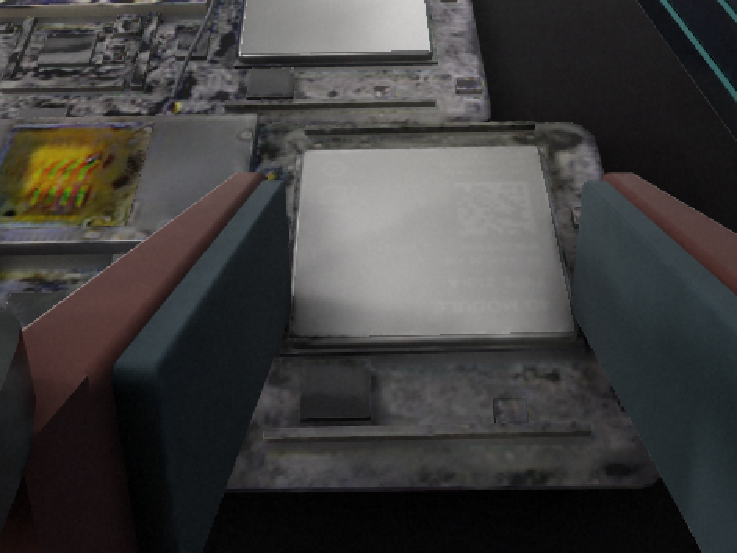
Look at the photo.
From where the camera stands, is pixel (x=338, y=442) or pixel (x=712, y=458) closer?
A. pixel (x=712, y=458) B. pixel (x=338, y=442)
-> A. pixel (x=712, y=458)
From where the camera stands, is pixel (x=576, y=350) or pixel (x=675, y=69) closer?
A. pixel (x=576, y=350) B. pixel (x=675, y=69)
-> A. pixel (x=576, y=350)
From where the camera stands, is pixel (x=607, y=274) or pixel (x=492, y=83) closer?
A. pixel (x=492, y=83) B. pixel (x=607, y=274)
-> B. pixel (x=607, y=274)
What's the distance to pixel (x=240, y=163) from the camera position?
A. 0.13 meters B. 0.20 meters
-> A. 0.13 meters
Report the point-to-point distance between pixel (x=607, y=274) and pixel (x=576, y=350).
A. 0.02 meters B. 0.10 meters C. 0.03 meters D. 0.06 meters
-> A. 0.02 meters
